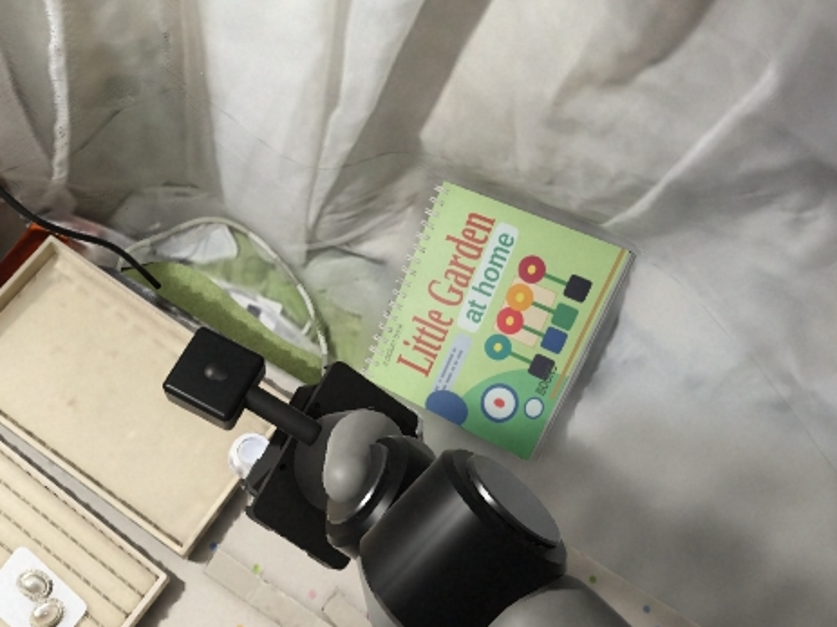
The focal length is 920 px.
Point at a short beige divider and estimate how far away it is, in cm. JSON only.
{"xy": [338, 615], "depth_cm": 61.7}
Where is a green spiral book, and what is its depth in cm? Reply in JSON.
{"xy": [499, 333], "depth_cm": 73.4}
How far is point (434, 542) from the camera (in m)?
0.336
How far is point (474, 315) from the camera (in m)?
0.741
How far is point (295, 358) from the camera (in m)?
0.823
